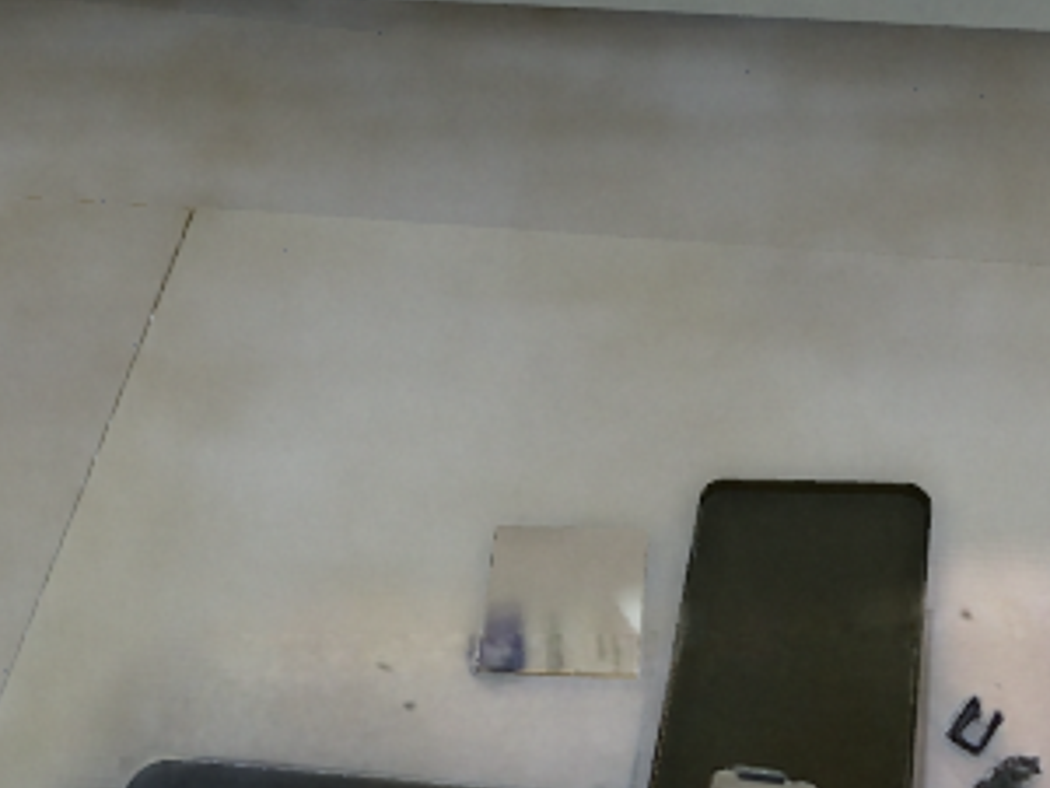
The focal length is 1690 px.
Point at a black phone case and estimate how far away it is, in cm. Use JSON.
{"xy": [757, 649], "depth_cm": 53.6}
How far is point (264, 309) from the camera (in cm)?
64.5
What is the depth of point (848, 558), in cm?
55.8
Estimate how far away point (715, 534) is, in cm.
56.6
